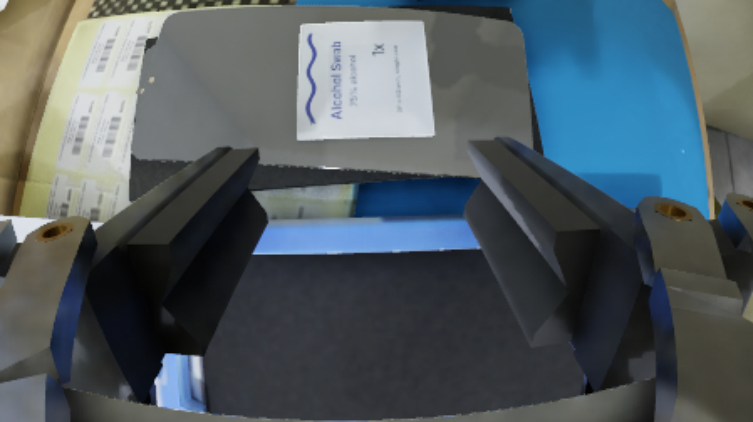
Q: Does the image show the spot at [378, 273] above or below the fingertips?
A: The spot at [378, 273] appears below the fingertips in the image.
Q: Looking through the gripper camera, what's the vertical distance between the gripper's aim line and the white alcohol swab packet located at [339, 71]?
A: It's 2.6 centimetres up.
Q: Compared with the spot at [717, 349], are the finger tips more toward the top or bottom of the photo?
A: The finger tips are closer to the top edge than the spot at [717, 349].
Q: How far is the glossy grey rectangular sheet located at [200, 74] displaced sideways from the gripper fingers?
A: Looks like 6.9 centimetres left.
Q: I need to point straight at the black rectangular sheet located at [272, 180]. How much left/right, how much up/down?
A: Shift 3.5 centimetres left and 1.3 centimetres down.
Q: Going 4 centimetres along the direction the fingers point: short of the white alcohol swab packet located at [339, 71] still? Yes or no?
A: Yes
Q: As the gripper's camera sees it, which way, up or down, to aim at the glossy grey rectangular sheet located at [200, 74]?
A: Up in the wrist-cam view.
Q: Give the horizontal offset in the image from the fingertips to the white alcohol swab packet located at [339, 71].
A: Looks like 1.0 centimetres left.
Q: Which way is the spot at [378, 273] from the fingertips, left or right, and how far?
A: Roughly 0.5 centimetres right for the spot at [378, 273].
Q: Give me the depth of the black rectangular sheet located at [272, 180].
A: Depth: 14.7 centimetres.
